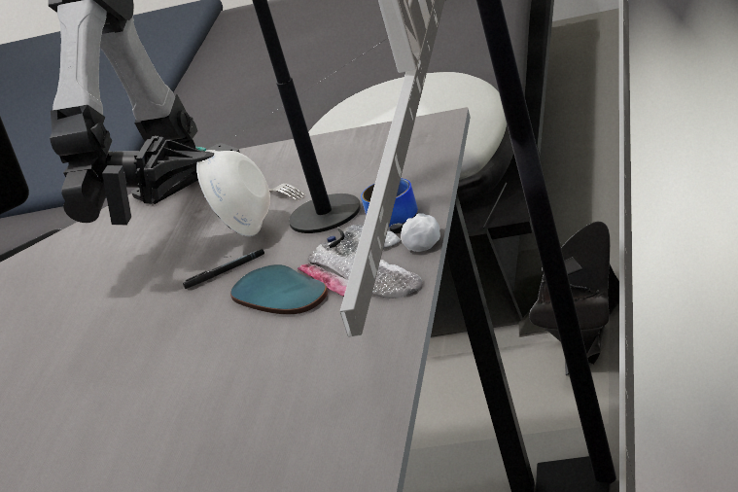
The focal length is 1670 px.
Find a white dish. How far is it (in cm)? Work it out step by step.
Position in the image: (240, 199)
Edge pixels: (205, 159), (264, 218)
Size in pixels = √((264 - 205)² + (218 - 159)²) = 83 px
Physical size ≈ 13.2 cm
Depth = focal length · physical size / size in pixels = 1670 · 13.2 / 83 = 265.6 cm
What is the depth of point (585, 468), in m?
3.101
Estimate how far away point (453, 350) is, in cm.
363.1
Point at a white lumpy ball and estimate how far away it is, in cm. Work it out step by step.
Position in the image: (420, 237)
Edge pixels: (402, 242), (438, 223)
Size in pixels = √((438 - 402)² + (242 - 223)²) = 41 px
Physical size ≈ 6.2 cm
Depth = focal length · physical size / size in pixels = 1670 · 6.2 / 41 = 252.5 cm
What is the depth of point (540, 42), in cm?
440.1
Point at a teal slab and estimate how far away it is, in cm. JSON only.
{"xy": [263, 282], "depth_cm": 249.9}
